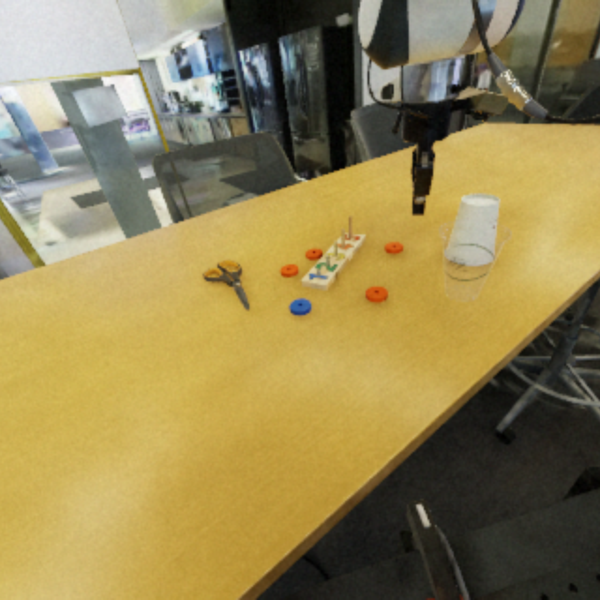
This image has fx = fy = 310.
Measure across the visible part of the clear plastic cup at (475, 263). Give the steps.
Actual span ≈ 12.4 cm
Edge pixels: (475, 219), (475, 299)
Apparent span = 299 - 219 = 80 px
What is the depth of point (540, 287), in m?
0.51
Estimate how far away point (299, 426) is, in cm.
35.8
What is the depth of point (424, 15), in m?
0.33
